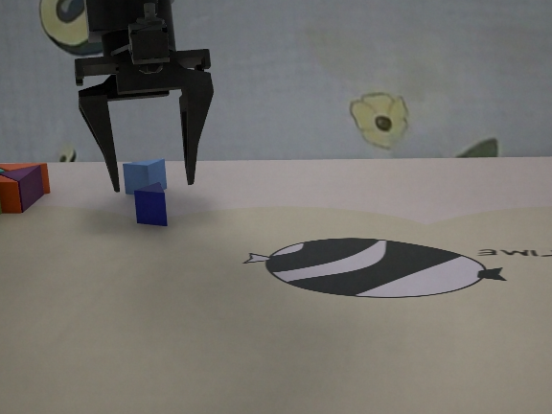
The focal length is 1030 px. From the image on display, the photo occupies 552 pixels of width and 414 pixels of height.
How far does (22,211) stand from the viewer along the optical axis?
0.870 m

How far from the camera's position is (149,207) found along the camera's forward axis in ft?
2.672

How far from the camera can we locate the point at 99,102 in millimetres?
770

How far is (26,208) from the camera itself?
0.878 meters

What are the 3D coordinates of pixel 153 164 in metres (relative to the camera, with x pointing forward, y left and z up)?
(0.901, 0.107, 0.037)

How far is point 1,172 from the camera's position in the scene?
894 mm

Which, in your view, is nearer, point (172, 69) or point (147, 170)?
point (172, 69)

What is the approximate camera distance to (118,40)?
2.568ft

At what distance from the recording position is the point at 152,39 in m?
0.707

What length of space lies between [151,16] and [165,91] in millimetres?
118

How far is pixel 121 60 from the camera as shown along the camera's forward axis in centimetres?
77.4

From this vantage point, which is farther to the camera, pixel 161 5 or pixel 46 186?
pixel 46 186

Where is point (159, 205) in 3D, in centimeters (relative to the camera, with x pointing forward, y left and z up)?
(80.9, 9.1, 0.1)

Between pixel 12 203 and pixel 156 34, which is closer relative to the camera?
pixel 156 34

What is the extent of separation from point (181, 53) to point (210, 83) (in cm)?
3.2

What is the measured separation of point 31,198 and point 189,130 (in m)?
0.181

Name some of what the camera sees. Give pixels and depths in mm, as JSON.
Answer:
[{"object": "orange triangular block", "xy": [11, 196], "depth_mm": 866}, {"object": "purple triangular block", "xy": [29, 178], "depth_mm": 886}, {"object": "dark blue triangular block", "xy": [145, 197], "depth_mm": 813}]

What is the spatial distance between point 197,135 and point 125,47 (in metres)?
0.091
